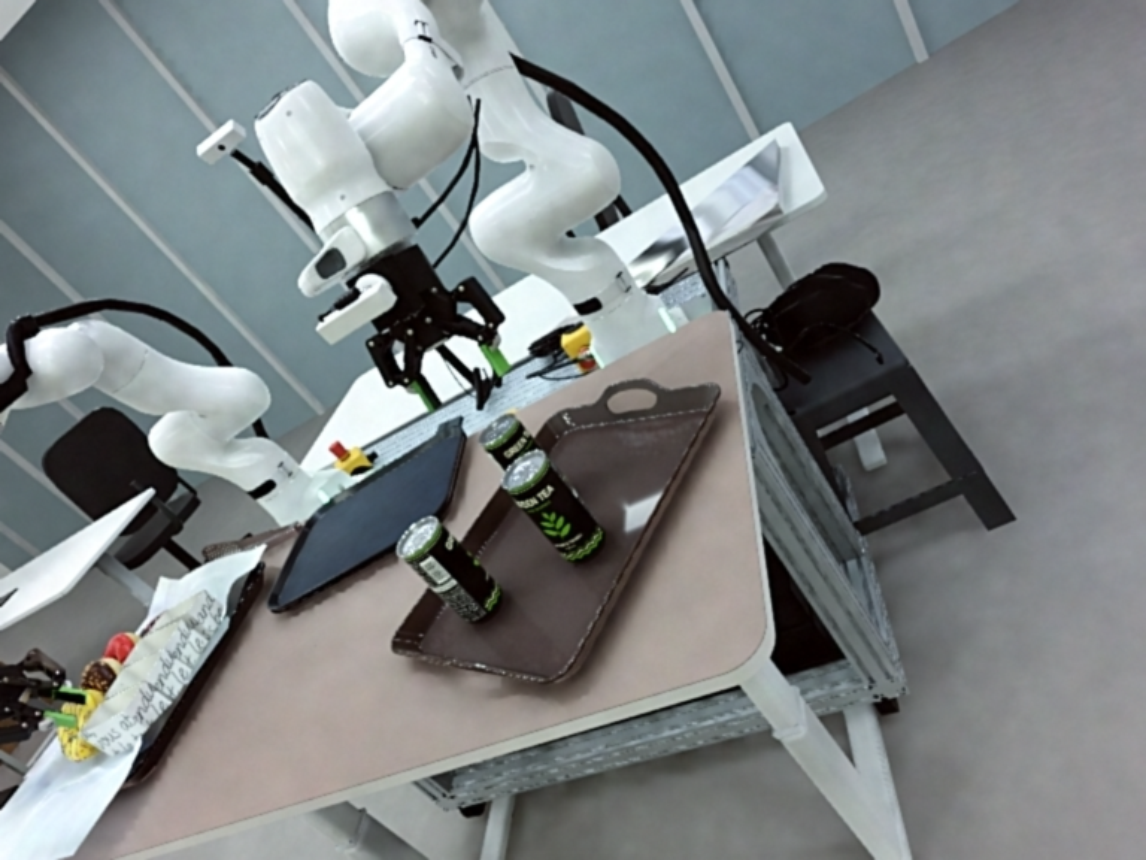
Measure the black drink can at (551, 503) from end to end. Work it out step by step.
Physical span ~ 12.6 cm
Edges: (516, 461), (595, 556)
Span in the image = sqrt((595 - 516)**2 + (556 - 461)**2) = 124 px
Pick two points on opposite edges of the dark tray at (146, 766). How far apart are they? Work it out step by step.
Physical span ~ 35.4 cm
Edges: (130, 785), (263, 570)
Span in the image = sqrt((263 - 130)**2 + (785 - 570)**2) = 253 px
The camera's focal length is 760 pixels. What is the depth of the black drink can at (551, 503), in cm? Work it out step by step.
Distance = focal length * physical span / span in the image = 760 * 12.6 / 124 = 77.2 cm
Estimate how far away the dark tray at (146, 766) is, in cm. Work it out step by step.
Distance = focal length * physical span / span in the image = 760 * 35.4 / 253 = 106.3 cm
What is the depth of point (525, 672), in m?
0.703
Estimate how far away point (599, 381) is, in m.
1.100
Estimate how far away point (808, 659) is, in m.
1.449
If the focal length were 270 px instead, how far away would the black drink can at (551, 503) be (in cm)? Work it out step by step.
Distance = focal length * physical span / span in the image = 270 * 12.6 / 124 = 27.4 cm
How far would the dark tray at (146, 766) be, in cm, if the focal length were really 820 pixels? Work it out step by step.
Distance = focal length * physical span / span in the image = 820 * 35.4 / 253 = 114.7 cm
